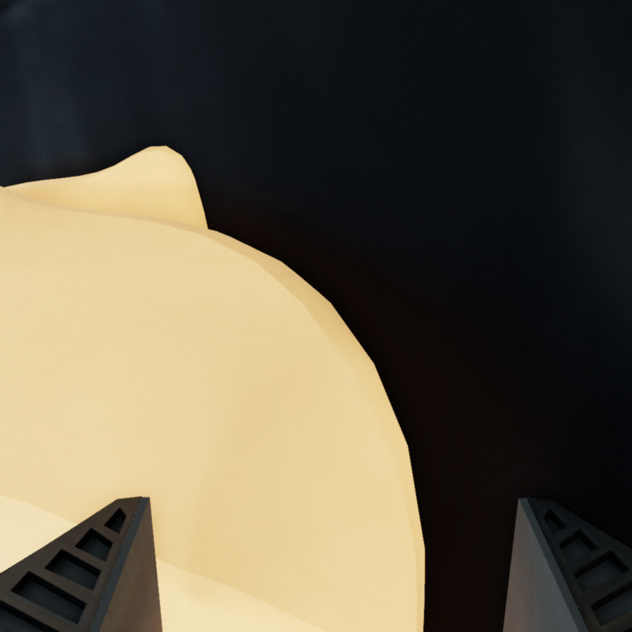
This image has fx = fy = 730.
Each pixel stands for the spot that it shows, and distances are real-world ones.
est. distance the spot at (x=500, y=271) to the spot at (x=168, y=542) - 66 millimetres
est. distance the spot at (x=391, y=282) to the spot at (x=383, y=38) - 38 millimetres
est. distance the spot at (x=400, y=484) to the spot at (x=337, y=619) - 21 millimetres
